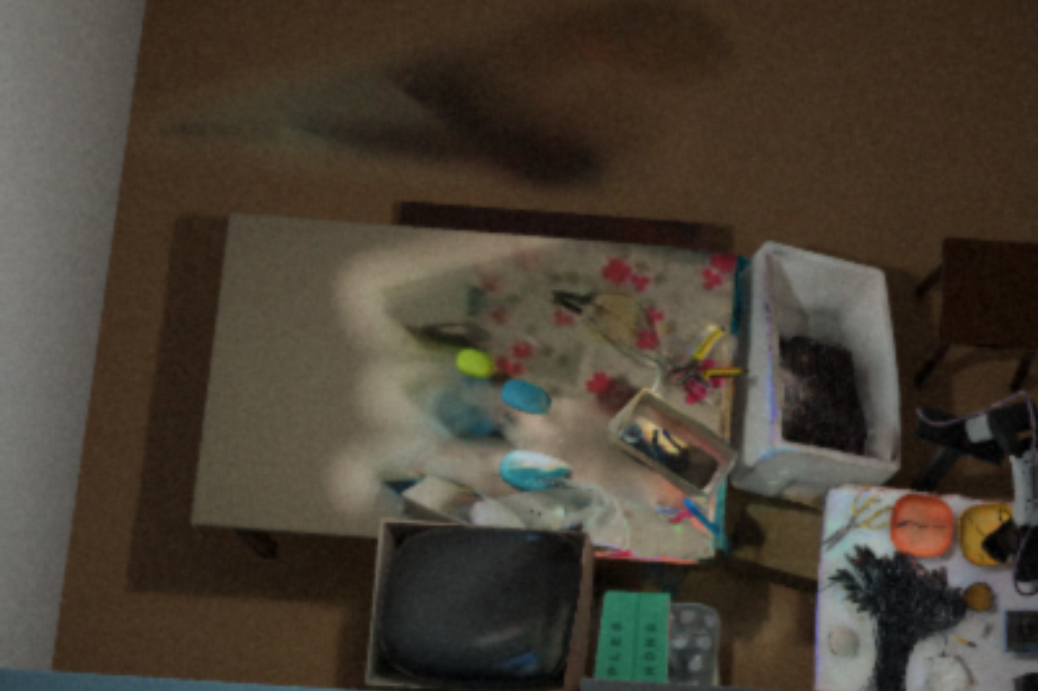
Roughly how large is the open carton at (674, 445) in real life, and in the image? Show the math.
Actual size ≈ 28.3 cm
Opposite edges: (621, 409), (724, 479)
Apparent size = √((724 − 621)² + (479 − 409)²) = 125 px
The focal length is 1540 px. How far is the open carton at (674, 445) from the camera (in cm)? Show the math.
Distance = focal length × actual size / apparent size = 1540 × 28.3 / 125 = 348.7 cm
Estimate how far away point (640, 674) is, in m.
3.460
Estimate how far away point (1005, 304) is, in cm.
381.5
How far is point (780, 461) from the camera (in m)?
3.572
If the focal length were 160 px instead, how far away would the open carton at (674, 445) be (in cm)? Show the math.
Distance = focal length × actual size / apparent size = 160 × 28.3 / 125 = 36.2 cm
